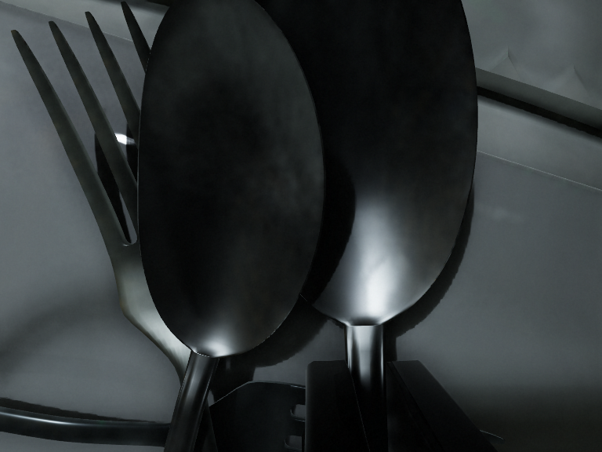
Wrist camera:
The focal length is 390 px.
<question>How far back from the lens is the spoon at pixel (245, 153)?</question>
<answer>0.070 m</answer>
<question>distance from the spot at (574, 71) to the spoon at pixel (245, 153)?</question>
<answer>0.101 m</answer>
<question>What distance is the spot at (128, 176) from the camera at?</question>
<answer>0.080 m</answer>
<question>checking depth order, the spot at (574, 71) or the spot at (52, 424) nearer the camera?</question>
<answer>The spot at (52, 424)</answer>
